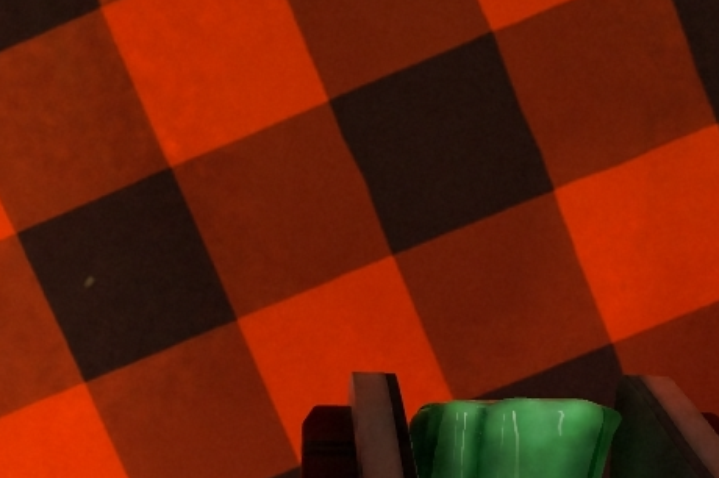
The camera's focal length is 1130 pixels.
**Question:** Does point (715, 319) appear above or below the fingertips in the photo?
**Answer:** Above.

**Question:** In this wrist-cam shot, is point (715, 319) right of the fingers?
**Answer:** Yes

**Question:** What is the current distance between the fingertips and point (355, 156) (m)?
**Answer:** Approximately 0.106 m.

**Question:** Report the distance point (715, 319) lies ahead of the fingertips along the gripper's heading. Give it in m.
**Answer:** Roughly 0.101 m.

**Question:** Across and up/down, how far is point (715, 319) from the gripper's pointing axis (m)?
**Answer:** 0.070 m to the right, 0.019 m down.

